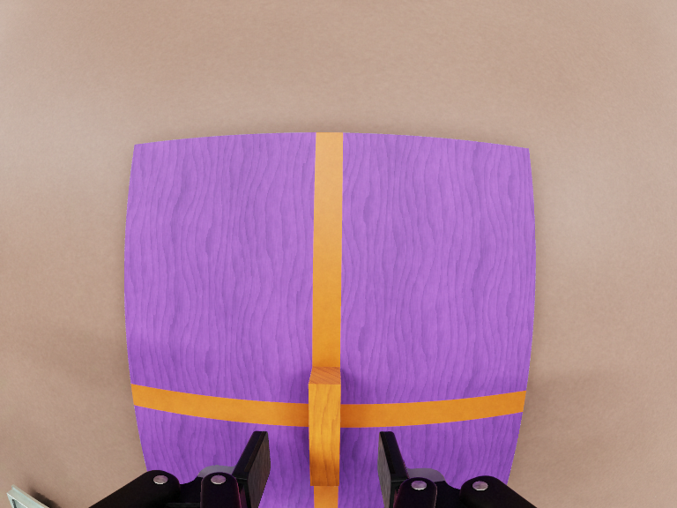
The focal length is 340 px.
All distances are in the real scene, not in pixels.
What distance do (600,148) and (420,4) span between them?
170mm

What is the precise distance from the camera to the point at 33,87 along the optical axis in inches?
7.35

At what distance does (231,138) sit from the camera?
0.542 ft

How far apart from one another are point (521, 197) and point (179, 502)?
20.6cm

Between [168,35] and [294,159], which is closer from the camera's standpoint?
[294,159]

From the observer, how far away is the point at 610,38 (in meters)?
0.193

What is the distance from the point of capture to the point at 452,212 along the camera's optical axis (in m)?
0.165

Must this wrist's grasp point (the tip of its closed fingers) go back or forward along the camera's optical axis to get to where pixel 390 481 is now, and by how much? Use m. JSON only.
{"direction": "back", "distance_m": 0.038}

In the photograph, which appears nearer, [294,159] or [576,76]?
[294,159]

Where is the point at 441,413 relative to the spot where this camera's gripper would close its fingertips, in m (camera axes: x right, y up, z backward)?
(0.062, 0.000, -0.030)

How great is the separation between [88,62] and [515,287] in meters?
0.347

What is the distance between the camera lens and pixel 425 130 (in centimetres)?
18.7

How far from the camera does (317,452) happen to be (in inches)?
5.32

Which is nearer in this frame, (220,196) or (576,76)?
(220,196)

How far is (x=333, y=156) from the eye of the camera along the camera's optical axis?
0.543ft

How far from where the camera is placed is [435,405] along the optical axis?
0.162 m

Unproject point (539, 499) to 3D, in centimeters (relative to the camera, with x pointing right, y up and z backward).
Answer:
(15.7, -19.3, -18.0)

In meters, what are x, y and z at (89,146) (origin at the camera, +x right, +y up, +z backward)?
(-0.178, 0.077, -0.185)

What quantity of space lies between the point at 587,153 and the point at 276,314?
0.236 metres

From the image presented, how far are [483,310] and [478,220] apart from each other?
4.8cm

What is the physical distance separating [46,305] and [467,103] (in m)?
0.329

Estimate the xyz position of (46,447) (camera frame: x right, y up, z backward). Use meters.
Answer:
(-0.254, -0.168, -0.177)

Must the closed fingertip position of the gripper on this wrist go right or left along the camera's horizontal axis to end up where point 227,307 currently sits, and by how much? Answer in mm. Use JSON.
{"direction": "left", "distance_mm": 50}

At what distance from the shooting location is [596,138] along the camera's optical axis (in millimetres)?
189

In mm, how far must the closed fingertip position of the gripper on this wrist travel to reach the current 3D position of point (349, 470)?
47
